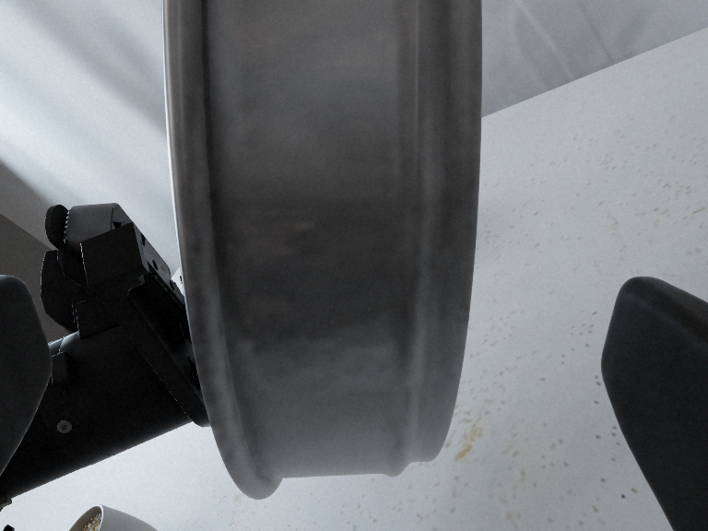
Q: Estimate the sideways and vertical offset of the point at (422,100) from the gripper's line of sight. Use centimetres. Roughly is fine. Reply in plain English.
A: 2 cm to the right and 4 cm up in the gripper's own frame.
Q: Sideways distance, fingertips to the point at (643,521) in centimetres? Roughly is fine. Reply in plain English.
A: Roughly 14 cm to the right for the point at (643,521).
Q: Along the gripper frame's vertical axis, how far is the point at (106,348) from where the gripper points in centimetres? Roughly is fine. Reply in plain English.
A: Estimate: 9 cm down.
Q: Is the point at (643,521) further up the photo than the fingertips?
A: No.
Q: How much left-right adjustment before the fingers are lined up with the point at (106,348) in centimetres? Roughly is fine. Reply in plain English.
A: Looks like 10 cm to the left.
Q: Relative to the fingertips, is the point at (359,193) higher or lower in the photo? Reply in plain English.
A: The point at (359,193) is higher in the photo.
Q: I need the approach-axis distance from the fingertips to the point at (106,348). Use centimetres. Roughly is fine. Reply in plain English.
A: Around 11 cm to go.
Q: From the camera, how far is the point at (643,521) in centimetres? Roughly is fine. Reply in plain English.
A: The point at (643,521) sits about 27 cm away.
